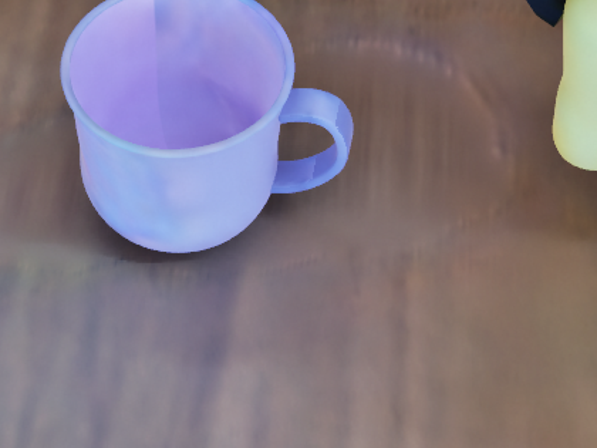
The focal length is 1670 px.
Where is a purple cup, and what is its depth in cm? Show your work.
Pixel: (138, 101)
Opposite edges: (81, 171), (291, 46)
Span in the image = sqrt((291 - 81)^2 + (171 - 46)^2) = 244 px
Real span: about 5.7 cm
Depth = focal length * real span / span in the image = 1670 * 5.7 / 244 = 39.0 cm
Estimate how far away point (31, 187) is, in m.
0.413
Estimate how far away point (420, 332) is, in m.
0.386
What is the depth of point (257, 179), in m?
0.383
